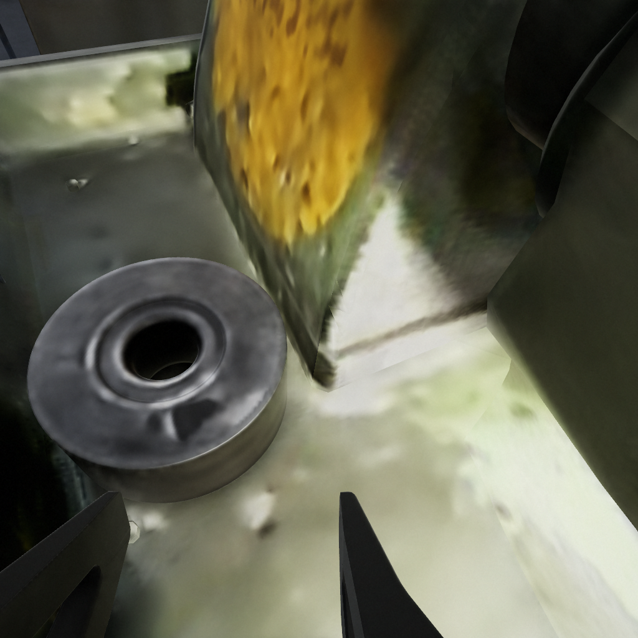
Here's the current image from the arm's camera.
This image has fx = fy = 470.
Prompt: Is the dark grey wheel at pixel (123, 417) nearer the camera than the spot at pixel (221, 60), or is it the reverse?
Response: dark grey wheel at pixel (123, 417)

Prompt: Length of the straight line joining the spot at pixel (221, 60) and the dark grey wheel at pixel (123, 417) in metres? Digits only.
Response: 0.192

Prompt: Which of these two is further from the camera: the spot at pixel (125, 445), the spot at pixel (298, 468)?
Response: spot at pixel (298, 468)

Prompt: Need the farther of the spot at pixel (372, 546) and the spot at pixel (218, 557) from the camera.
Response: spot at pixel (218, 557)

